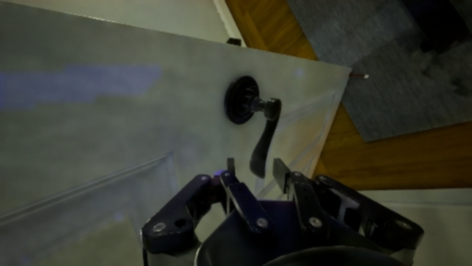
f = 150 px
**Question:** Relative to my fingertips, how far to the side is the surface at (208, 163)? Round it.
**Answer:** Should be 6 cm left.

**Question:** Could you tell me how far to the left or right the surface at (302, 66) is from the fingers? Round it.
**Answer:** Roughly 13 cm right.

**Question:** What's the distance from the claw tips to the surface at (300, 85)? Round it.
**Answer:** 25 cm from the fingertips.

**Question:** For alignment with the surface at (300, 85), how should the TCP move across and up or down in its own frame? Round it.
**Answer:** Shift 13 cm right and 11 cm up.

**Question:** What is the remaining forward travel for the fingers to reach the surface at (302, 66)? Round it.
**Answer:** 16 cm or so.

